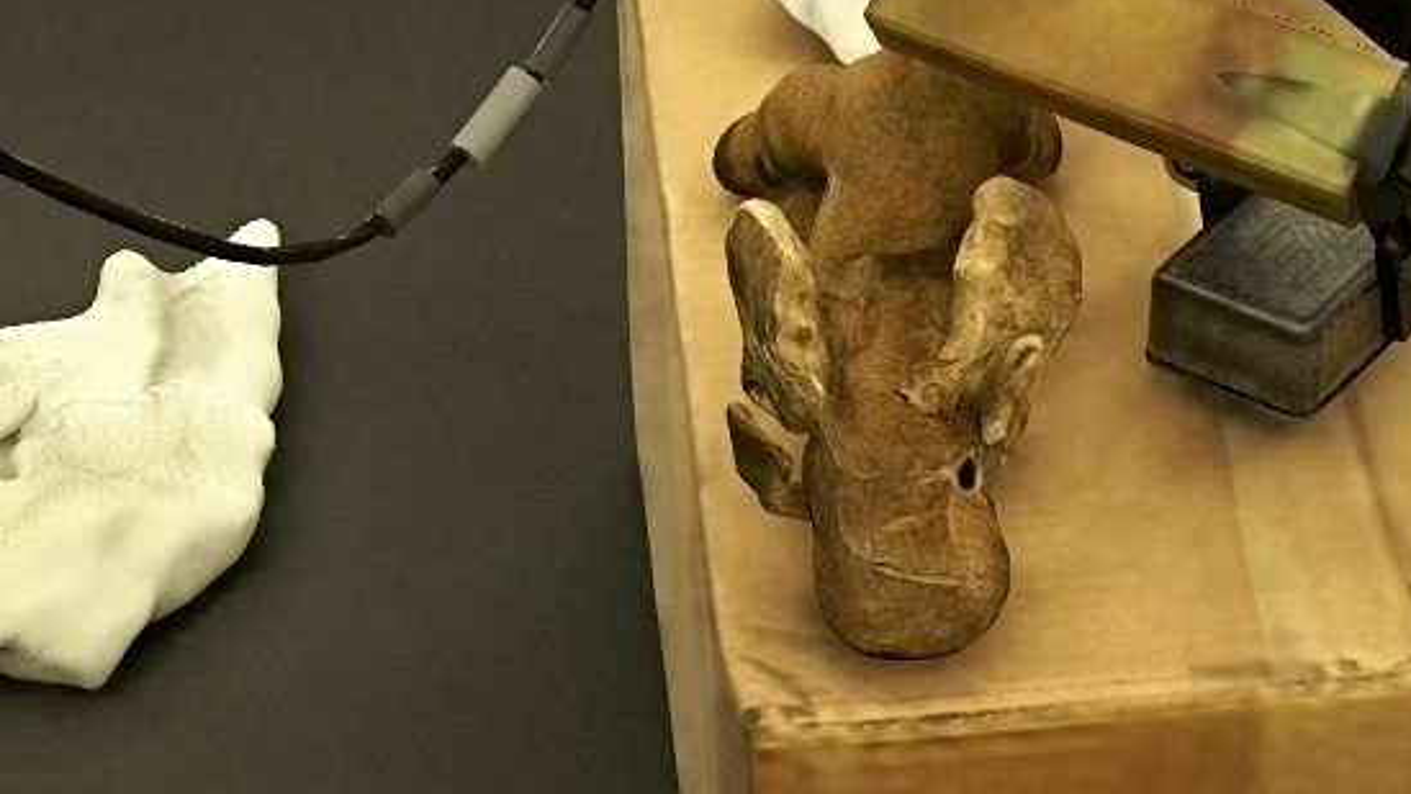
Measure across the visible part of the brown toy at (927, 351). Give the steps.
Actual size ≈ 8.2 cm
Endpoints: (743, 361), (1058, 345)
Size in the image = √((1058 - 743)² + (361 - 345)²) = 315 px
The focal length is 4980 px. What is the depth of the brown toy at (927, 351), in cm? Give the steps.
Depth = focal length × actual size / size in the image = 4980 × 8.2 / 315 = 129.6 cm
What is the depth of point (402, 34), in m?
1.989
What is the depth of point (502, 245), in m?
1.869
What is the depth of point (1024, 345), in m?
1.253
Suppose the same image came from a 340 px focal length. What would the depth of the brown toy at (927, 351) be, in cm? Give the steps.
Depth = focal length × actual size / size in the image = 340 × 8.2 / 315 = 8.9 cm
